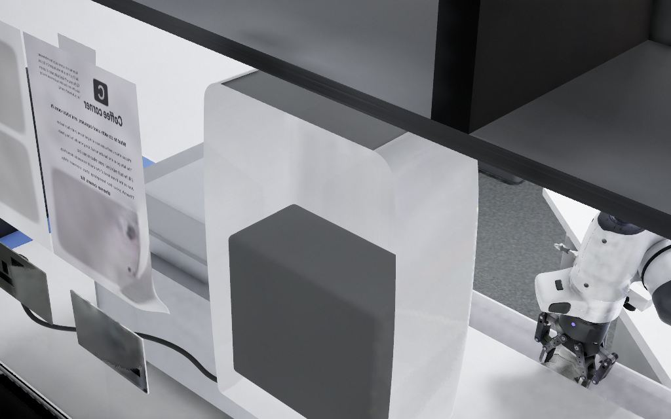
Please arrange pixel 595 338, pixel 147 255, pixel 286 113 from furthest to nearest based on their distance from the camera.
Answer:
pixel 595 338, pixel 147 255, pixel 286 113

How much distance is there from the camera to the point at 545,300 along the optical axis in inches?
62.20

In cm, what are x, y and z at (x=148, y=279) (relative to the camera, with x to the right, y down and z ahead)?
(-21.1, 7.9, 120.9)

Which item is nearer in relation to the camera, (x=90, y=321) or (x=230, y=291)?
(x=230, y=291)

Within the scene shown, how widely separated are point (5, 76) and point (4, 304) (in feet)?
1.951

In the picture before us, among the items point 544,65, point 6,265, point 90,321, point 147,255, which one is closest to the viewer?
point 544,65

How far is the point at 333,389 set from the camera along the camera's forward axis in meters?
1.044

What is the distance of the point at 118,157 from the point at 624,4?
551 mm

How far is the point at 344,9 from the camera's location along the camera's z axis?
1019mm

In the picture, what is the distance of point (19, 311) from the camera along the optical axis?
1733 mm

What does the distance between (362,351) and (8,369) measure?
0.808 m

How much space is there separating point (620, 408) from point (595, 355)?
14.2 cm

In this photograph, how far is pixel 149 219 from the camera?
149.4 centimetres

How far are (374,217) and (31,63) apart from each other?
1.425 ft

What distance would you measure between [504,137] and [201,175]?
34.35 inches

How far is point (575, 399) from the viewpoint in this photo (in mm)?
1569

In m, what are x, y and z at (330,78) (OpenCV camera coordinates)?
(-0.004, -0.108, 0.880)

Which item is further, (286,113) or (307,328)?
(286,113)

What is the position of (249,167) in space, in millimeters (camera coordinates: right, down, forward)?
(-88, -43, 1098)

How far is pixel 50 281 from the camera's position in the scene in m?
1.806

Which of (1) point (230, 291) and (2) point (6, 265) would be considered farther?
(2) point (6, 265)

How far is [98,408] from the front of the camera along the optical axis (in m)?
1.536

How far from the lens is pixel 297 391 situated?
1.090m
